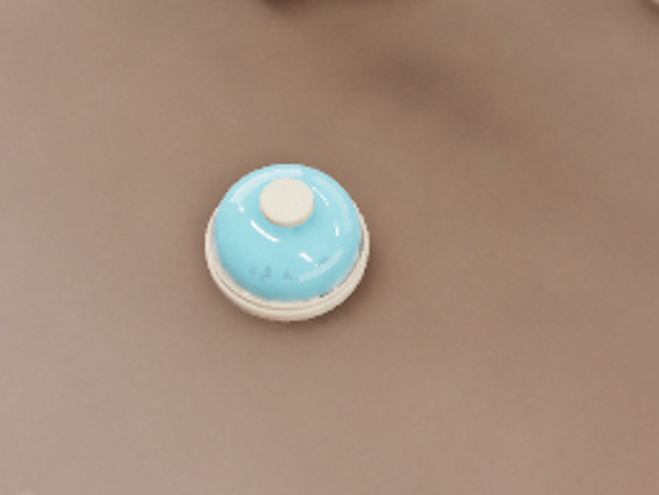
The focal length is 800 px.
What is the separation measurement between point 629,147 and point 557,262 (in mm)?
77

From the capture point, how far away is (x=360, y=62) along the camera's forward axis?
15.49 inches

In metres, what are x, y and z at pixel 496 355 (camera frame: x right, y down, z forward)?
(0.067, 0.043, 0.320)

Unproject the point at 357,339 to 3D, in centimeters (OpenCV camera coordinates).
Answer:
(1.2, 3.7, 32.1)

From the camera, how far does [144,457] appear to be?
296 mm

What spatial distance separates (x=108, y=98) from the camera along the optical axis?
377 mm

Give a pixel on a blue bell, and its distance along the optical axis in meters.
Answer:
(291, 232), 0.306 meters

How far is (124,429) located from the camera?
0.988ft

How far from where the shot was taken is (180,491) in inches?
11.45

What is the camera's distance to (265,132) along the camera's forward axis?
0.370 meters

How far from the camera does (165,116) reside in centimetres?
37.3

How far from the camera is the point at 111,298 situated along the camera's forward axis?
327 mm
